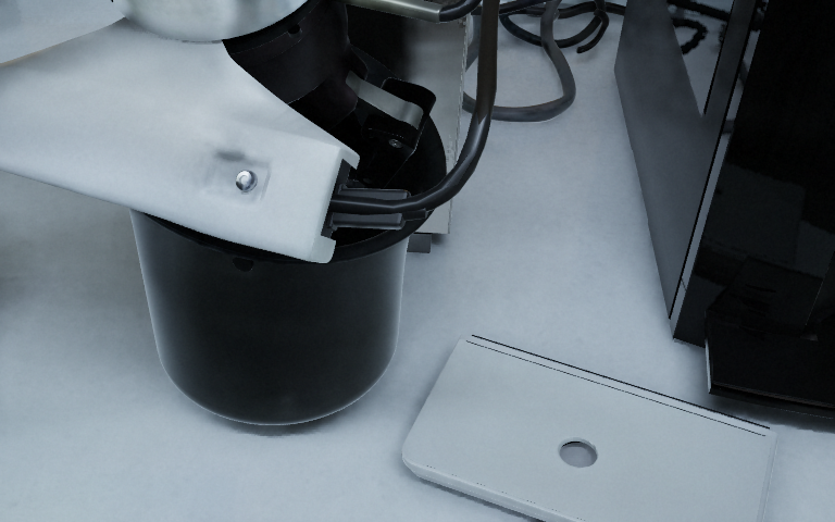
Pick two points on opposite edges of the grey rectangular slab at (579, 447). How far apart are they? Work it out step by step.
Physical size ≈ 17.4 cm
Edge pixels: (427, 399), (759, 504)
Size in pixels = √((759 − 427)² + (504 − 399)²) = 348 px
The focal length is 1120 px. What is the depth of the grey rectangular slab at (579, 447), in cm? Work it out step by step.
Depth = focal length × physical size ÷ size in pixels = 1120 × 17.4 ÷ 348 = 56.0 cm
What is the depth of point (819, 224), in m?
0.580
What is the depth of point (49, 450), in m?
0.582
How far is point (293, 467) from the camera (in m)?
0.583
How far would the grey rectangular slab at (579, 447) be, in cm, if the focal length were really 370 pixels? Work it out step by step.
Depth = focal length × physical size ÷ size in pixels = 370 × 17.4 ÷ 348 = 18.5 cm
